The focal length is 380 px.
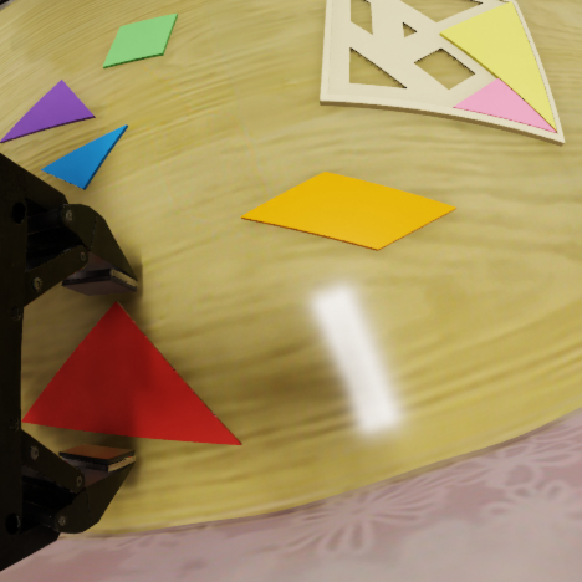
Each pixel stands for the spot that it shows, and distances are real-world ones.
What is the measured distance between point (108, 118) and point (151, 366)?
145 millimetres

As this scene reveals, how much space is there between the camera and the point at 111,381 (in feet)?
0.51

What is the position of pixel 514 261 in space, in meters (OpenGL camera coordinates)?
(0.099, 0.016, -0.152)

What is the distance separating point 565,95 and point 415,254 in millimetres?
155

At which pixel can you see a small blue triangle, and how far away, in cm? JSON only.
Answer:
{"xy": [85, 158], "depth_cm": 18.3}

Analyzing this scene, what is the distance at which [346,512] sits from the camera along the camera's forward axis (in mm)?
115

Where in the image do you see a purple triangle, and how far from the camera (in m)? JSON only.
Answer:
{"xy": [72, 111], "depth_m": 0.193}

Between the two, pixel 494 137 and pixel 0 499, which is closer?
pixel 0 499

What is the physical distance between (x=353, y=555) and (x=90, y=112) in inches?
9.70

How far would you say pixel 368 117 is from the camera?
0.17 metres

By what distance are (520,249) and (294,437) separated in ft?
0.43

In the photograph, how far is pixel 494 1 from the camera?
188 millimetres

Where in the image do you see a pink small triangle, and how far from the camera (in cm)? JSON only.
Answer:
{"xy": [495, 103], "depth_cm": 16.5}

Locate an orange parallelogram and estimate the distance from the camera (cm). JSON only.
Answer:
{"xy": [338, 205], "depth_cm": 16.2}

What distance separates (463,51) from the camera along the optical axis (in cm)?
17.7

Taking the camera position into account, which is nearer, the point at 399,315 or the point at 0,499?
the point at 0,499

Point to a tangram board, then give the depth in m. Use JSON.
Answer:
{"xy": [396, 57], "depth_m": 0.178}

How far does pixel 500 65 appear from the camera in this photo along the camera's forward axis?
171 mm

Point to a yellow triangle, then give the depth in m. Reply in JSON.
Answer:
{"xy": [498, 35], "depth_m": 0.177}

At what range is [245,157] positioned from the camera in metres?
0.17

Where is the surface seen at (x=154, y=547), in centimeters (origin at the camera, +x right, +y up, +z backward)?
(-5.4, -10.0, -12.0)

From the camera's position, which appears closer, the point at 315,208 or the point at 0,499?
the point at 0,499

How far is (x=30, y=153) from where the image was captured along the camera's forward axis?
0.634 ft
